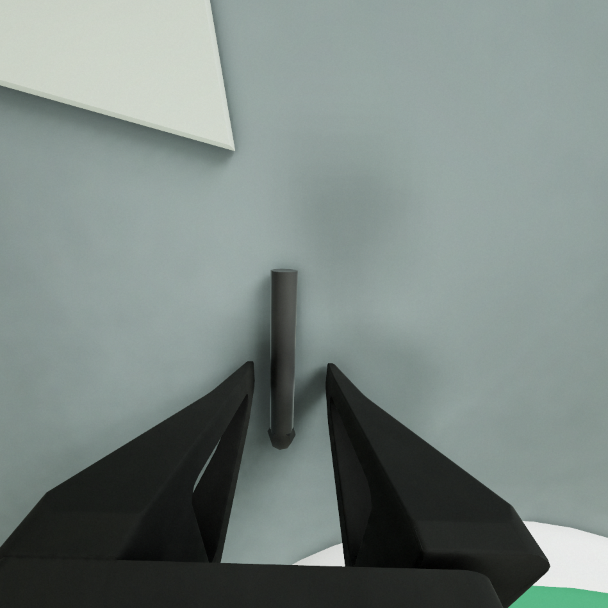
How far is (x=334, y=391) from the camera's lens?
9.1 cm

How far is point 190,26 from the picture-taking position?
0.234 ft

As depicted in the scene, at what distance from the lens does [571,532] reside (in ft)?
0.482

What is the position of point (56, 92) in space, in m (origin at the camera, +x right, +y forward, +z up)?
(-0.085, 0.075, 0.072)

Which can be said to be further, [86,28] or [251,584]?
[86,28]

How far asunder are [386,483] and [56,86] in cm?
15.0

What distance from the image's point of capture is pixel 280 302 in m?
0.093

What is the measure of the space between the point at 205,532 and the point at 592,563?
8.00 inches

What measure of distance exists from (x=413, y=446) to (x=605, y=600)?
0.651ft

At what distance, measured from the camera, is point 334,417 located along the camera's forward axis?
98 millimetres

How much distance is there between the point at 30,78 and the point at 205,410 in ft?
0.409

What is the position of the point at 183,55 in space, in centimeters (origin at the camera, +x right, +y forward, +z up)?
(-4.0, 7.3, 8.2)

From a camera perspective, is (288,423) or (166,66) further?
(288,423)

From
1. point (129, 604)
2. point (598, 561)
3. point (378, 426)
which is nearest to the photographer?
point (129, 604)

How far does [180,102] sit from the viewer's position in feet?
0.253

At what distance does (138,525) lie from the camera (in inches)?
1.38

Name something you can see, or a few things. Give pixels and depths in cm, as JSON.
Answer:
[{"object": "metal bolt", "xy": [288, 312], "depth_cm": 9.4}]

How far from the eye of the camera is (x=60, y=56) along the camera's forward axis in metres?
0.072
